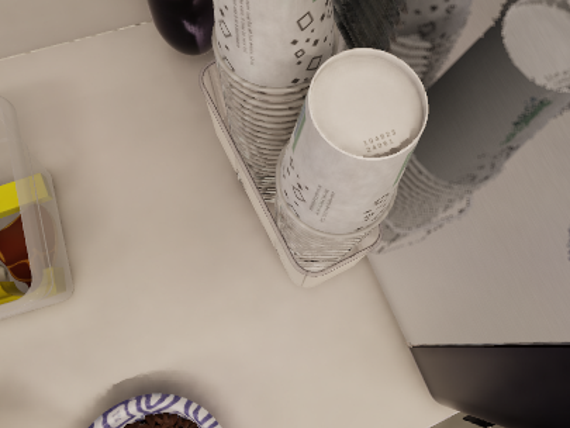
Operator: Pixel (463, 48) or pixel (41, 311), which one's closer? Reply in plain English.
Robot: Pixel (41, 311) and pixel (463, 48) differ in depth, and the closer of them is pixel (463, 48).
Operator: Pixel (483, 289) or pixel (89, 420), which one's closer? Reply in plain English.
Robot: Pixel (89, 420) and pixel (483, 289) differ in depth, and the closer of them is pixel (483, 289).
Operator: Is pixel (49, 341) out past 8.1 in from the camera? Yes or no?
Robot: yes
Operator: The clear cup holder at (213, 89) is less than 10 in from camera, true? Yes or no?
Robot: no
